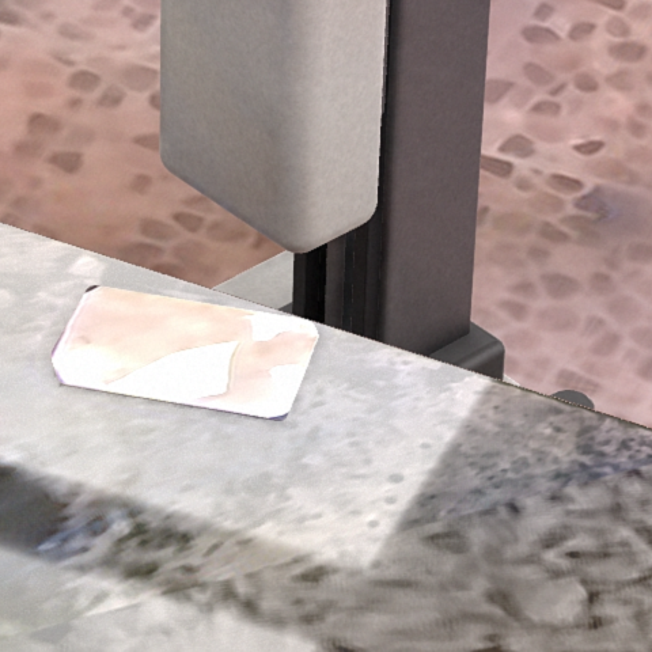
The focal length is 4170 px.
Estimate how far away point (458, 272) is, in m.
3.297
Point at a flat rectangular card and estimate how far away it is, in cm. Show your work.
Position in the image: (193, 340)
Edge pixels: (62, 332), (304, 372)
Size in pixels = sqrt((304 - 62)^2 + (372 - 332)^2) = 245 px
Physical size: about 15.2 cm
Distance from the camera = focal length * physical size / size in pixels = 4170 * 15.2 / 245 = 258.7 cm
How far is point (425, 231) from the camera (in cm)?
324.1
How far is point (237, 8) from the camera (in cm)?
301.7
